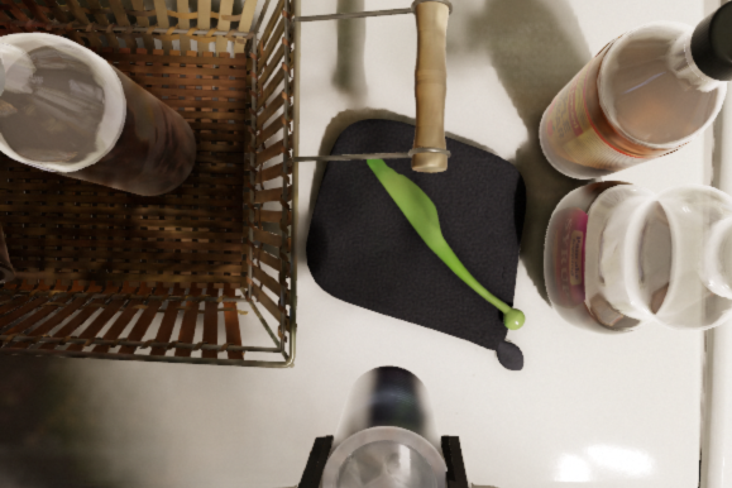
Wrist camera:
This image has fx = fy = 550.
Query: The green utensil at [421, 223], left of the hand or right of it?
Result: Right.
Query: Distance of the syrup bottle at [607, 258] from the gripper fingertips, in cm?
Result: 17.0cm.
Query: the dark cloth at [384, 263] less than 13cm from the end effector fingertips
Result: Nope.
Query: The bottle at [635, 73] is to the right of the end effector, true?
Result: Yep.
